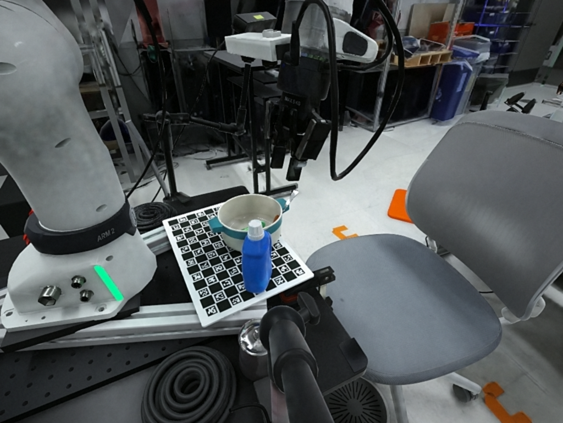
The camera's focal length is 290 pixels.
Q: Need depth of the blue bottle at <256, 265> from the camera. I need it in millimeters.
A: 436
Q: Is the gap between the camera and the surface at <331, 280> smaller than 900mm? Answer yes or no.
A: yes
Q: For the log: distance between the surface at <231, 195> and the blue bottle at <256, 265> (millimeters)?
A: 437
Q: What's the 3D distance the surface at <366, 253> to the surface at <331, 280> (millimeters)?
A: 462
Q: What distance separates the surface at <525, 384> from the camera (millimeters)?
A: 1153
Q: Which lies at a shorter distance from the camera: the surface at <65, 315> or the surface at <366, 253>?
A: surface at <65, 315>
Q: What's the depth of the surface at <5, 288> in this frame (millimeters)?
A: 500
